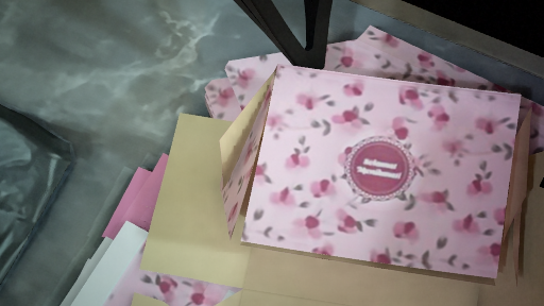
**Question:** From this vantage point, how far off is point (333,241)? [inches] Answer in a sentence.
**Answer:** From the lens, point (333,241) is about 34.1 inches away.

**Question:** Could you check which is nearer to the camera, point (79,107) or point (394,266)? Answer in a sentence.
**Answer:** For point (79,107) versus point (394,266), closer to the camera is point (394,266).

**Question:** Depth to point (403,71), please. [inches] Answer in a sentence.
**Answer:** Measured from the camera, point (403,71) is 39.0 inches away.

